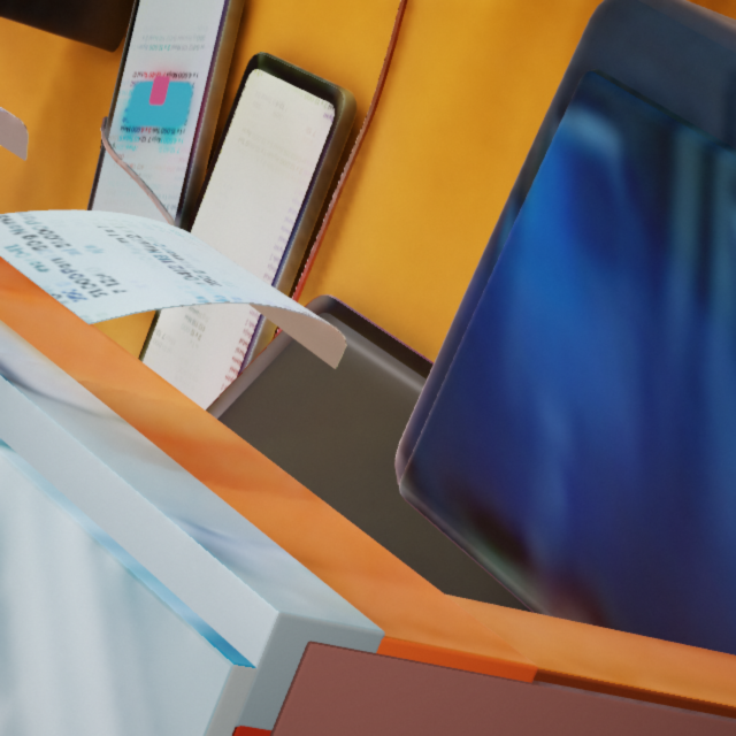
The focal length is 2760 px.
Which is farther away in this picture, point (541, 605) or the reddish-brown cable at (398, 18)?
The reddish-brown cable at (398, 18)
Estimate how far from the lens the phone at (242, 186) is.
Approximately 120.5 centimetres
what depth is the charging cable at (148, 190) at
Approximately 125.7 centimetres
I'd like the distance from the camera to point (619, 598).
Approximately 83.8 centimetres
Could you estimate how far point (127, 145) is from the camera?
Approximately 128.6 centimetres
